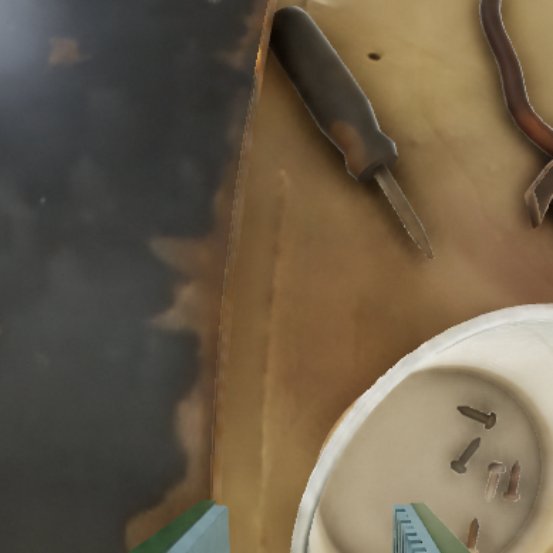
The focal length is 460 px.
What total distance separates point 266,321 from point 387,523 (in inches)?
3.44

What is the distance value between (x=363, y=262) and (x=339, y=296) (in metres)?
0.02

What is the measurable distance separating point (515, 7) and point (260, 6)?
0.15 meters

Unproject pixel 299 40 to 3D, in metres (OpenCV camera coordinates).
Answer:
(0.007, -0.096, 0.173)

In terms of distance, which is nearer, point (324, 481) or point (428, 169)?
point (324, 481)

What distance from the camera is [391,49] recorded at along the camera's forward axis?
0.20 m

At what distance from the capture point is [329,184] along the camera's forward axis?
0.595ft

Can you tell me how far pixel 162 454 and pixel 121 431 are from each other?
0.01m

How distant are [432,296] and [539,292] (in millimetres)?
47

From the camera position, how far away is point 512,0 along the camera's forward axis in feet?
0.67

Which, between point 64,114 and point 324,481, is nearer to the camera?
point 324,481

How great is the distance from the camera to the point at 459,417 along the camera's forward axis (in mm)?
156

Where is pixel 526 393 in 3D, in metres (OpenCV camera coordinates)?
(0.091, 0.042, 0.148)

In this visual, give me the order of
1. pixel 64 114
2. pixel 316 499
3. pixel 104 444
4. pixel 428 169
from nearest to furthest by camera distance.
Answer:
1. pixel 316 499
2. pixel 104 444
3. pixel 64 114
4. pixel 428 169

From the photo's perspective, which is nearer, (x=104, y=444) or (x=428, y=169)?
(x=104, y=444)

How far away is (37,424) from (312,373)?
0.320 feet

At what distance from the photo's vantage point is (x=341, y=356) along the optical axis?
166 mm

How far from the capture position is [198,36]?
15.9 cm

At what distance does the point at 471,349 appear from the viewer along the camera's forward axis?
0.407 ft

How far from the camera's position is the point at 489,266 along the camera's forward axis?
0.17 metres

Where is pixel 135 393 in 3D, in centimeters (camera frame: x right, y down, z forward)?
(-4.3, 3.4, 13.1)

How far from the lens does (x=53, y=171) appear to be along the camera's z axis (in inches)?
5.87

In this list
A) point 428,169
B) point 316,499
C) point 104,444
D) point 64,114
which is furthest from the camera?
point 428,169
